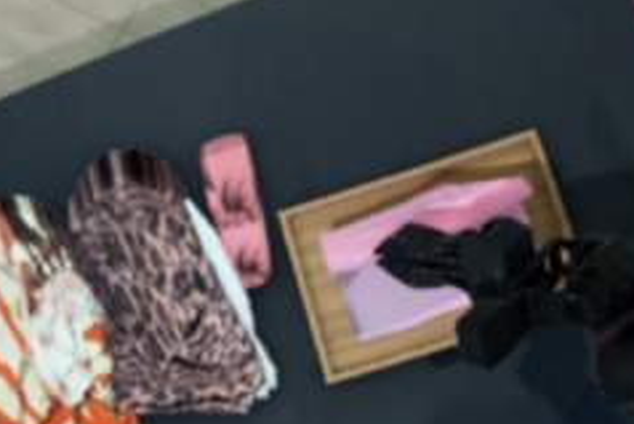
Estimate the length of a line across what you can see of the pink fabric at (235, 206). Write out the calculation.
Real size: about 20.0 cm
Edge pixels: (220, 138), (253, 287)
Apparent size = sqrt((253 - 220)^2 + (287 - 138)^2) = 153 px
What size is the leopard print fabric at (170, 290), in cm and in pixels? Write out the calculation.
Real size: about 35.0 cm
Edge pixels: (135, 149), (201, 412)
Apparent size = sqrt((201 - 135)^2 + (412 - 149)^2) = 271 px
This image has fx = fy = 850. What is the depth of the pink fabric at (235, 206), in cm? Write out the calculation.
Depth = focal length * real size / apparent size = 850 * 20.0 / 153 = 111.1 cm
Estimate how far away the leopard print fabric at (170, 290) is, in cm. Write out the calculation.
Depth = focal length * real size / apparent size = 850 * 35.0 / 271 = 109.8 cm
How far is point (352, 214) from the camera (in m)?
1.051
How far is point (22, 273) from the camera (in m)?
1.114
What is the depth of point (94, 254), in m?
1.083
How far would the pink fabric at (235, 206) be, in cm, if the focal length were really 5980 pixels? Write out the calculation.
Depth = focal length * real size / apparent size = 5980 * 20.0 / 153 = 781.7 cm
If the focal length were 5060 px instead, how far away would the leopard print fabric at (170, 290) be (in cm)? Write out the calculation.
Depth = focal length * real size / apparent size = 5060 * 35.0 / 271 = 653.5 cm
